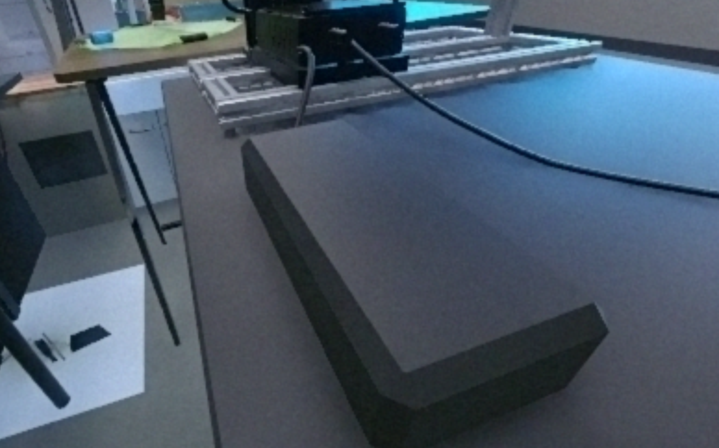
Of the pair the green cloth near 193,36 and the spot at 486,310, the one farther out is the green cloth near 193,36.
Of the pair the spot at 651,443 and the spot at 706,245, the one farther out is the spot at 706,245.
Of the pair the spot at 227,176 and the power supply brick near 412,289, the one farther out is the spot at 227,176.
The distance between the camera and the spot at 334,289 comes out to 9.6 cm.
